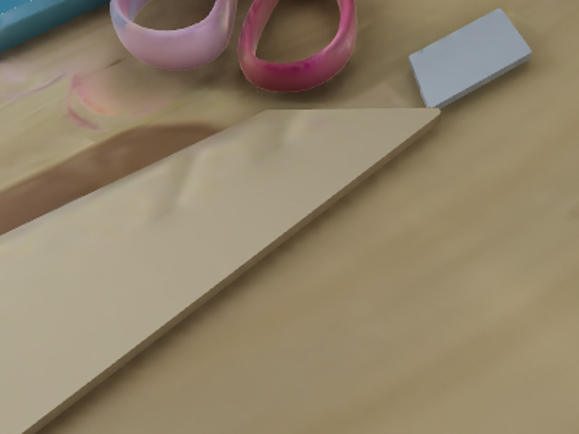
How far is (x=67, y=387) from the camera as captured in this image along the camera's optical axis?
10.7cm

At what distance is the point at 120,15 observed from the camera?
14.8 cm

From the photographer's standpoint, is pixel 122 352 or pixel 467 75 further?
pixel 467 75

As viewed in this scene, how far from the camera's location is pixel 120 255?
12.1 centimetres

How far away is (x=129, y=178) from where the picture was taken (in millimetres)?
132

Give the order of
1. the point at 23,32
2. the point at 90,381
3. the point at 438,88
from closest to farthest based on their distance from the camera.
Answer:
1. the point at 90,381
2. the point at 438,88
3. the point at 23,32

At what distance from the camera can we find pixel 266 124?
5.35 inches

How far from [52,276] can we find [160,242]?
18mm

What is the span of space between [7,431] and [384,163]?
0.071m

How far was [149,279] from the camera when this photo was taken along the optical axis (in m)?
0.117

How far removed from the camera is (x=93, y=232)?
0.125m

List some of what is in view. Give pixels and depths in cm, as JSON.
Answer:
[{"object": "small rectangular block", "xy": [494, 35], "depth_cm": 14.4}]

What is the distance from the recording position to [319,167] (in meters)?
0.128

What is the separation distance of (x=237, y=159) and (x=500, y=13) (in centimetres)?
6.0

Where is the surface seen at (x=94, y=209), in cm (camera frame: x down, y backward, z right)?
(-0.1, -12.8, -3.3)

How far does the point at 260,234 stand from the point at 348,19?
5.0cm

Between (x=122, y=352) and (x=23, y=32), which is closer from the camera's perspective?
(x=122, y=352)

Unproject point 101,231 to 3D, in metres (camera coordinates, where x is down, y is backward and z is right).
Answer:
(0.002, -0.125, -0.031)
